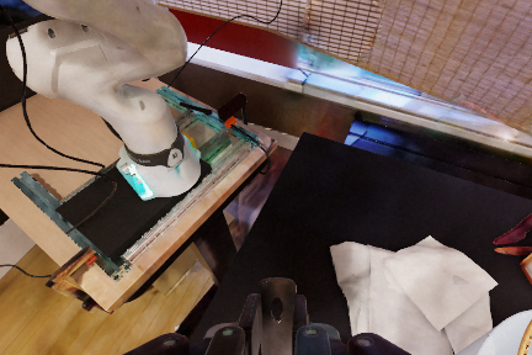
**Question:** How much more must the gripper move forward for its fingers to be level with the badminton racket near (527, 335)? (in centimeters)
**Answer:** 13.7 cm

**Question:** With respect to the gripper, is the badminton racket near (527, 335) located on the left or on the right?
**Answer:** right

